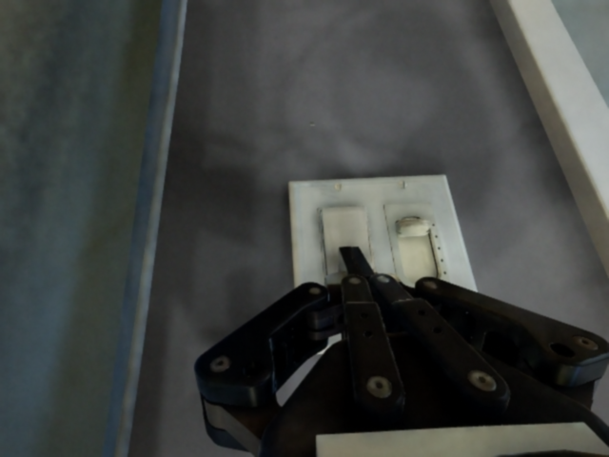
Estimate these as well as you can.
Tell me the distance from the viewpoint to the spot at pixel 487,84. [inches] -> 9.6 inches
depth from camera for the slider switch at 401,228
[inches] -> 7.3 inches
What's the distance from my viewpoint to the spot at pixel 319,241? [inches] -> 7.3 inches
Please determine whether the spot at pixel 451,185 is closer to the camera than the spot at pixel 170,423. Yes or no? -> no
I want to know how far the spot at pixel 475,89 is from the camera. [inches] -> 9.5 inches
What's the length of the vector from the spot at pixel 451,185 to the slider switch at 401,228? [inches] -> 2.4 inches
Taking depth into account, what's the distance between the spot at pixel 319,241 and the spot at pixel 170,423? [inches] -> 5.1 inches
